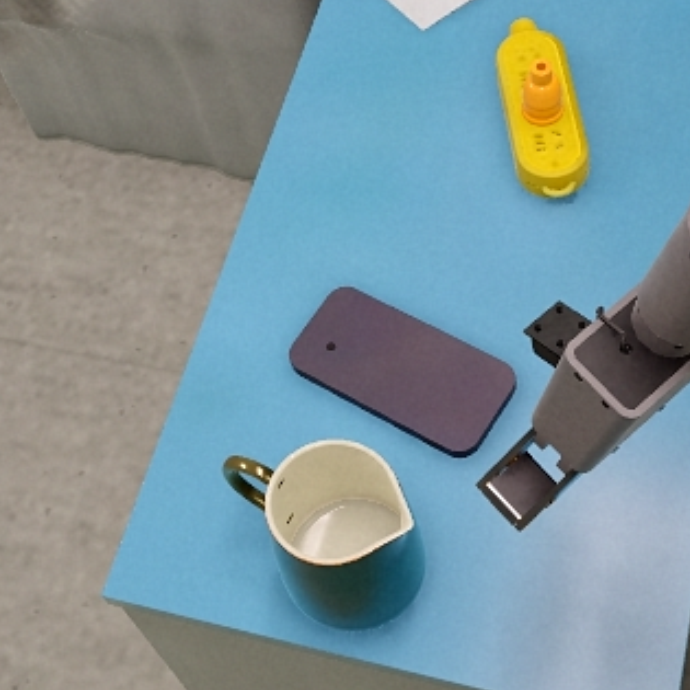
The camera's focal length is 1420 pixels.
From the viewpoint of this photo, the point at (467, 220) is 1.142 m away.
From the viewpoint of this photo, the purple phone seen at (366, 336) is 1.088 m away.
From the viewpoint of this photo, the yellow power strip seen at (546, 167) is 1.120 m away.
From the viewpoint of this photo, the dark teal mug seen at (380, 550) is 0.898 m away.
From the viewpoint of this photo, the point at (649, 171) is 1.141 m away.
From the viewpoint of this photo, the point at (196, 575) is 1.025 m away.
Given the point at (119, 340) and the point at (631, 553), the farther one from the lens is the point at (119, 340).
